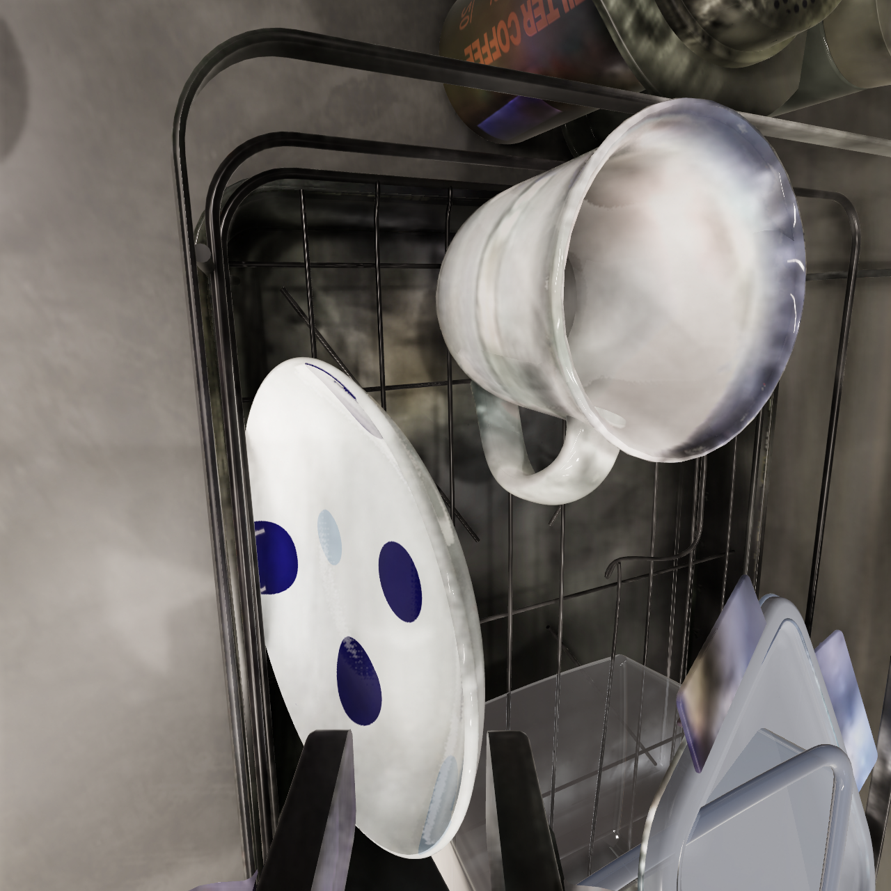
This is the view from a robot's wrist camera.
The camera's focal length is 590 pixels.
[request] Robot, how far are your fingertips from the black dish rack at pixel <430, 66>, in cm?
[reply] approx 14.3cm
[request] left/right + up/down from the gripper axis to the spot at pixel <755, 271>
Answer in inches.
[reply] Go 3.9in right and 3.5in up.
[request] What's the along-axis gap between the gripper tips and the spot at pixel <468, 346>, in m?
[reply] 0.106m forward.
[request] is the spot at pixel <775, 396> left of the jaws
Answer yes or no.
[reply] no
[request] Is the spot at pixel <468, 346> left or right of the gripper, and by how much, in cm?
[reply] My estimate is 1.2cm right.
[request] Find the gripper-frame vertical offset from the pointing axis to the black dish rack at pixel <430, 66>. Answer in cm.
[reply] You'd move 13.0cm up.
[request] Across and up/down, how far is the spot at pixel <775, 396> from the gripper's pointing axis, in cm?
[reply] Shift 18.2cm right and 3.1cm up.
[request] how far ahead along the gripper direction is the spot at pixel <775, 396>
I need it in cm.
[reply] 22.9cm more.
